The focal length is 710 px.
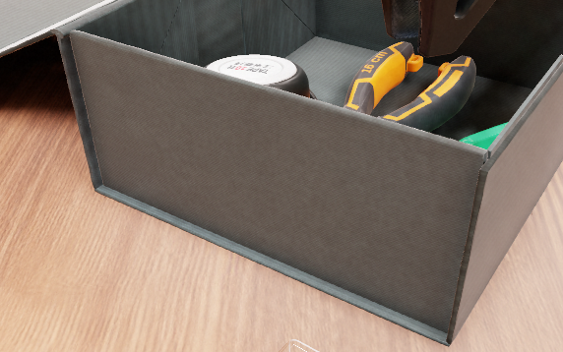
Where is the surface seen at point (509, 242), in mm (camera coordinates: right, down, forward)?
(90, 26, 282)

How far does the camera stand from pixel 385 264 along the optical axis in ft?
0.824

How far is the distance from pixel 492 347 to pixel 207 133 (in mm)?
129

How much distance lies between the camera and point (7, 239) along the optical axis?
304 millimetres

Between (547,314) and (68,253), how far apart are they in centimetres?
19.1

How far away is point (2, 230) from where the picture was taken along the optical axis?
0.309 metres

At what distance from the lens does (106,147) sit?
31.3 centimetres

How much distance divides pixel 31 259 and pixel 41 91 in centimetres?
15.0

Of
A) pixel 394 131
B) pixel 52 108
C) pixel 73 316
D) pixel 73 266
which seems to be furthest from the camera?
pixel 52 108

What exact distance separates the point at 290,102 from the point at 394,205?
0.159 ft

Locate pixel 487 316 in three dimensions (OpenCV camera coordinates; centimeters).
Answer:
(7.6, 5.1, 26.1)

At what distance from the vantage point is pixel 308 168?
0.248 metres

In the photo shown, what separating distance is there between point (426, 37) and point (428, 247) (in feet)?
0.224

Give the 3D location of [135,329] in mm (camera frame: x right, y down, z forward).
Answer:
(-54, 57, 260)

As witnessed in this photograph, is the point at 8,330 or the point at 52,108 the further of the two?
the point at 52,108

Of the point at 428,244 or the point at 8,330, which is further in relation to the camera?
the point at 8,330

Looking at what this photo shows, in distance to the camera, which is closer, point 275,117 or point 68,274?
point 275,117

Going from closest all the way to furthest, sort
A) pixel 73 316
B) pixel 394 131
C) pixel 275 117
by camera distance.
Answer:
pixel 394 131, pixel 275 117, pixel 73 316

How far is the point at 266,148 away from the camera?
255 mm

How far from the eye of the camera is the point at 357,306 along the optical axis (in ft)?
0.868

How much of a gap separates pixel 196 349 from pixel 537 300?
128 millimetres

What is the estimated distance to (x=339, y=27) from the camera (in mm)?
443

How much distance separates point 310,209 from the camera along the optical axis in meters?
0.259
